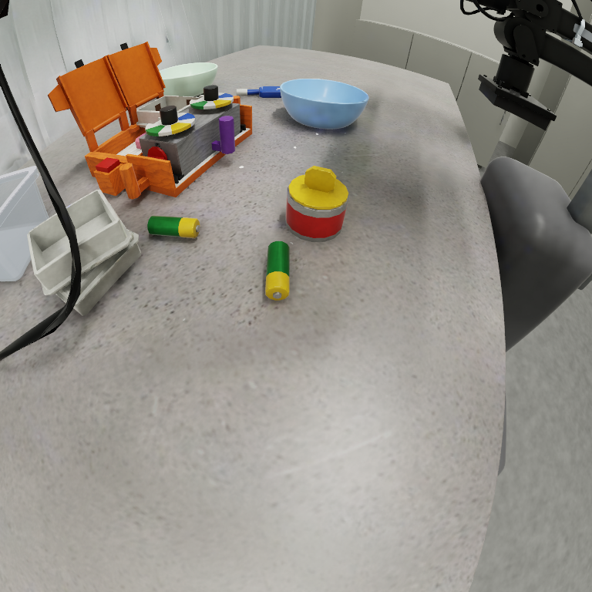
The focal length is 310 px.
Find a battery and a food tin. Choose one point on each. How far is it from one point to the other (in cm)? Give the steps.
Battery: at (275, 260), depth ≈ 21.5 cm
Food tin: at (332, 219), depth ≈ 23.4 cm
Offset across the image ≈ 5.6 cm
Depth offset = 23.4 - 21.5 = 1.9 cm
Total distance = √(offset across the image² + depth offset²) = √(5.6² + 1.9²) = 5.9 cm
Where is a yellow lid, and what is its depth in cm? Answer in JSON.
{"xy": [316, 182], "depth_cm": 22.9}
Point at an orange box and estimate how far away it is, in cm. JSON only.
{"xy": [101, 80], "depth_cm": 25.1}
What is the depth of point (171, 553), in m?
0.115
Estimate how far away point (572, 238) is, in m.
0.226
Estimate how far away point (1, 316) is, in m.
0.185
